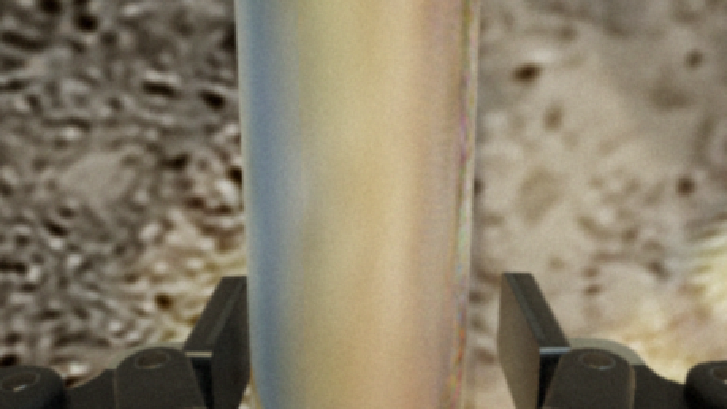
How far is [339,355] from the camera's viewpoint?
0.389 feet

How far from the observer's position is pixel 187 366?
0.340 ft

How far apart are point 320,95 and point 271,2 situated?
0.70 inches

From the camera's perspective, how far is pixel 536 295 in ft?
0.432

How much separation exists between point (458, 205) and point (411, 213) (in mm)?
12

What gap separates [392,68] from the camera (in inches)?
4.16

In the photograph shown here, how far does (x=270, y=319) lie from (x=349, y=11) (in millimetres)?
59

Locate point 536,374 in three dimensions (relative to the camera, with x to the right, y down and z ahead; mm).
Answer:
(31, 30, 114)

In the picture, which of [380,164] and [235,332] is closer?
[380,164]

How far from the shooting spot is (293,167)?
0.368 ft

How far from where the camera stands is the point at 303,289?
11.7 centimetres

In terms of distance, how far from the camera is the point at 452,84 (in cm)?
11.3

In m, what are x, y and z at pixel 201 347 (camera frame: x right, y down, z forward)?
(-0.028, 0.025, 0.114)

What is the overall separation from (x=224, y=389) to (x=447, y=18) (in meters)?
0.079

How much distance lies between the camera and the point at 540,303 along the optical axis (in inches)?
5.04

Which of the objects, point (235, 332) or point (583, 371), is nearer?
point (583, 371)

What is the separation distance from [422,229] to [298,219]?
22mm

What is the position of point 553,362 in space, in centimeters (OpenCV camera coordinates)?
(3.3, 2.7, 11.1)

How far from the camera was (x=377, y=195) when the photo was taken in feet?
0.364
